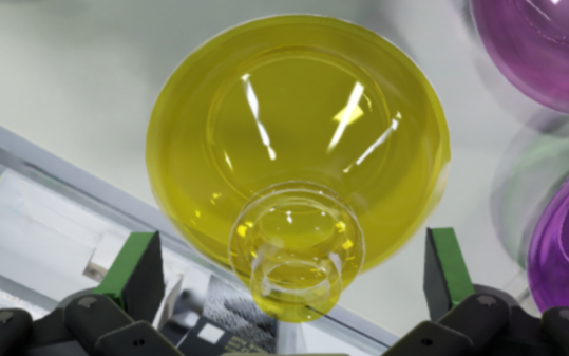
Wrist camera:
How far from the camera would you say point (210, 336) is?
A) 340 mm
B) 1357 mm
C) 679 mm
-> B
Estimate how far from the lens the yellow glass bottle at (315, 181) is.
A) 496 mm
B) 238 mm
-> B
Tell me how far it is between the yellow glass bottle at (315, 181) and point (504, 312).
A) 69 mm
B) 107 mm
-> B
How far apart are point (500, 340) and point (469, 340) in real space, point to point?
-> 20 mm.
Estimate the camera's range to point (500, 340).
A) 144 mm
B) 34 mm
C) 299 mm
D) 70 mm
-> A
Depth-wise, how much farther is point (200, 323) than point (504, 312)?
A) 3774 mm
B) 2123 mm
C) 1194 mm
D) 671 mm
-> C
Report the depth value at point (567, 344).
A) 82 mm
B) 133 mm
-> B
